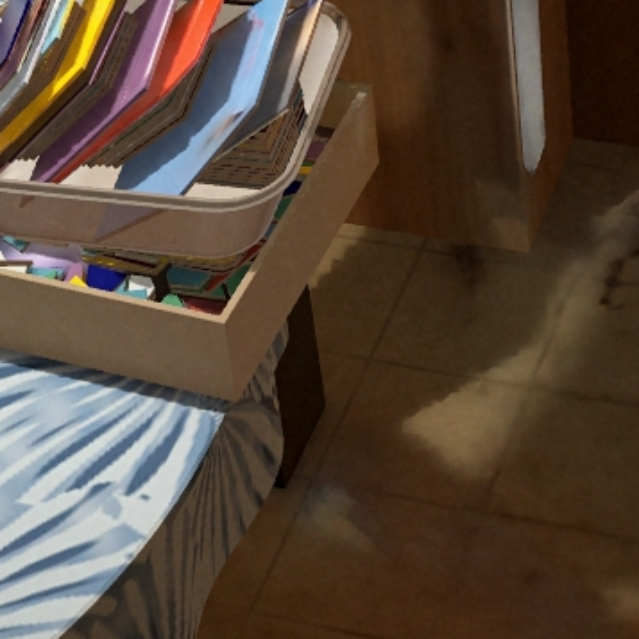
Is the gap between the camera and the wooden box near (93,342) smaller than 1 meter? Return a boolean. False
Could you tell me how far apart the light blue tile near (226,86) and the plastic tub near (131,228) really are, in meters? Just the number. 0.14
The spot at (208,183) and the wooden box near (93,342): distance, in meters? Just the number. 0.16
How far is the spot at (52,144) away from the spot at (312,264), in meters? Just the number. 0.24
Guess how far the light blue tile near (226,86) is from the lens. I need it in meters. Just the number. 2.00
